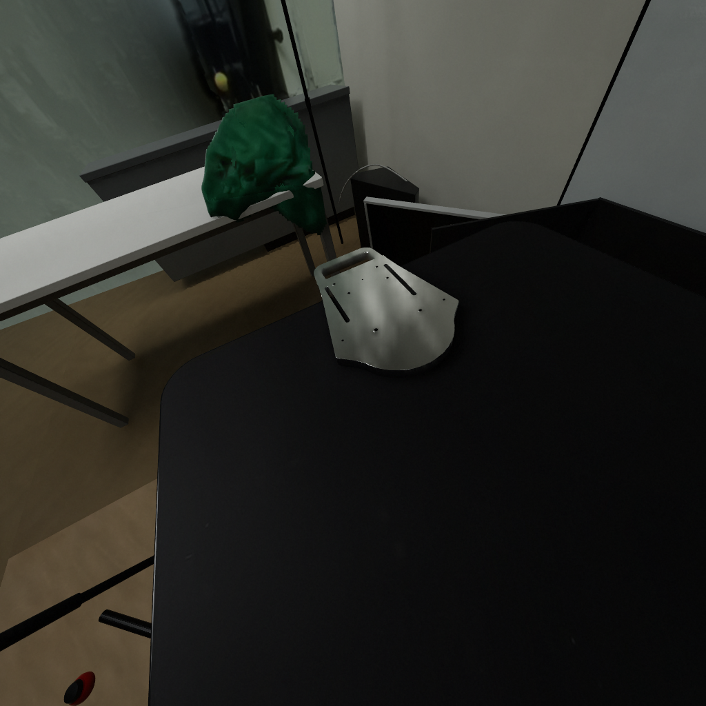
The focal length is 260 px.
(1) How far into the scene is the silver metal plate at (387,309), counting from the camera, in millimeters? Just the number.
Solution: 377
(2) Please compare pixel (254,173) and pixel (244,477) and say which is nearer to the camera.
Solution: pixel (244,477)
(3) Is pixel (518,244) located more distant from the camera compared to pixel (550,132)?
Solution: No.
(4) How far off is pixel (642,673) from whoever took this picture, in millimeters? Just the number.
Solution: 166
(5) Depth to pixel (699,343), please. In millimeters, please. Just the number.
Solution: 289
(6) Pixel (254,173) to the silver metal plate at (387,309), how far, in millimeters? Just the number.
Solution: 782
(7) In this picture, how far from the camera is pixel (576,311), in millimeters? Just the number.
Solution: 341
